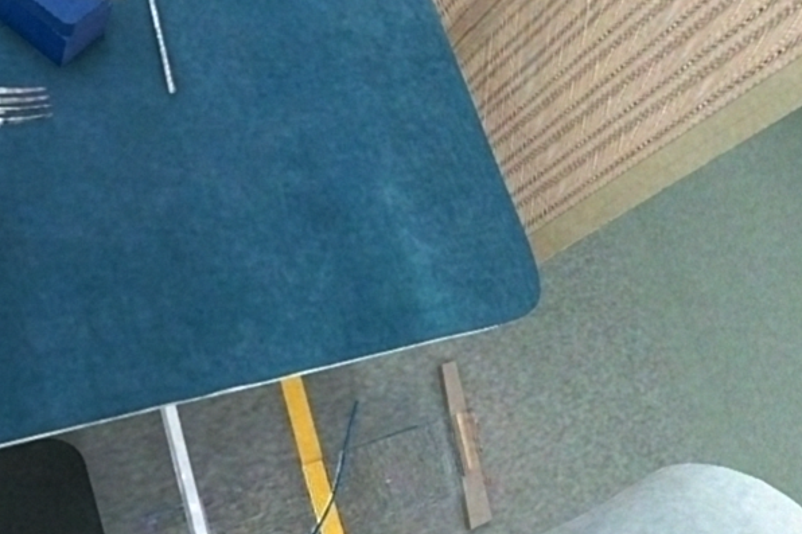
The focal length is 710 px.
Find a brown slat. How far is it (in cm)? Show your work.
Pixel: (462, 453)
Endpoints: (450, 362), (479, 525)
Apparent size = √((479 − 450)² + (525 − 362)²) = 166 px
Real size ≈ 35.7 cm
Distance = focal length × real size ÷ apparent size = 710 × 35.7 ÷ 166 = 152.7 cm
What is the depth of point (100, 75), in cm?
62.4
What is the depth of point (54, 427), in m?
0.505
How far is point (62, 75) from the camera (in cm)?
60.5
